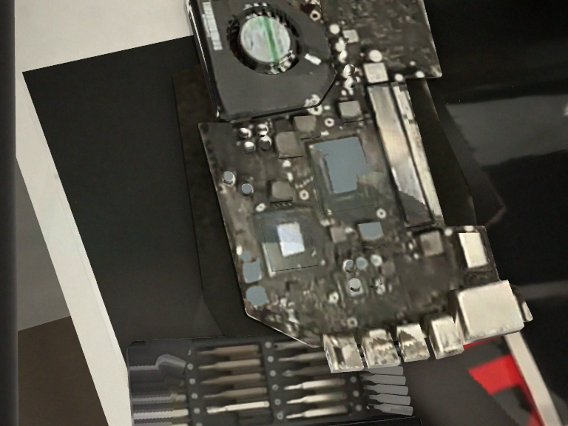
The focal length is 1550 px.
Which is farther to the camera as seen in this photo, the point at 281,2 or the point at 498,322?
the point at 281,2

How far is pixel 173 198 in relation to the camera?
2.395 ft

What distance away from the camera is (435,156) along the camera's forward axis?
0.763 meters

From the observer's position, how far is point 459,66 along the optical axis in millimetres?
794

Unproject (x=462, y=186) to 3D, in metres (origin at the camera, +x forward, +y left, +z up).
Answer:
(0.762, -0.088, 0.013)

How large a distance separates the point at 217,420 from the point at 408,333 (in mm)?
97

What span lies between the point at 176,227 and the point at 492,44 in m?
0.201

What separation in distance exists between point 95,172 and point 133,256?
0.045 m

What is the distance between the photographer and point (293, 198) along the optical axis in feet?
2.393

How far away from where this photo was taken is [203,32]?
2.463 feet

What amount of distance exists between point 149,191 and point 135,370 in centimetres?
9.0

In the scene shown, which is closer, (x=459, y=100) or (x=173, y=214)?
(x=173, y=214)

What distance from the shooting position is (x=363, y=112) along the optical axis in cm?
75.7

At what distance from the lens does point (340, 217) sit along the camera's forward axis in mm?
731

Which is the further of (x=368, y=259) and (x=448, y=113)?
(x=448, y=113)

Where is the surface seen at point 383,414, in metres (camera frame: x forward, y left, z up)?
(0.704, -0.045, -0.092)

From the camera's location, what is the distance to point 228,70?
2.445 feet
